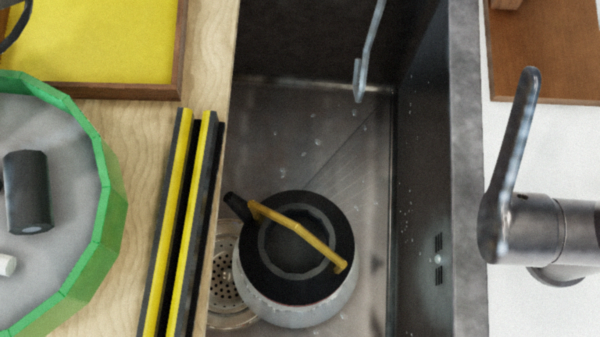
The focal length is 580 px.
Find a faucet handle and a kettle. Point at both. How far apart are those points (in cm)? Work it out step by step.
Faucet handle: at (502, 225), depth ≈ 31.4 cm
Kettle: at (294, 225), depth ≈ 41.5 cm
Gap across the image ≈ 11.4 cm
Depth gap = 41.5 - 31.4 = 10.1 cm
Distance = √(gap across the image² + depth gap²) = √(11.4² + 10.1²) = 15.2 cm
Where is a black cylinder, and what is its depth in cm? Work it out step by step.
Position in the image: (20, 202)
Opposite edges: (23, 149), (32, 234)
Span in pixels = √((32 - 23)² + (234 - 149)²) = 85 px
Actual span ≈ 4.8 cm
Depth = focal length × actual span / span in pixels = 580 × 4.8 / 85 = 32.8 cm
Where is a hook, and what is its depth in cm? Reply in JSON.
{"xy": [380, 10], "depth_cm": 37.0}
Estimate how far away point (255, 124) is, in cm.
64.7
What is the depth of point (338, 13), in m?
0.532
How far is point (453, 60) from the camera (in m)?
0.445
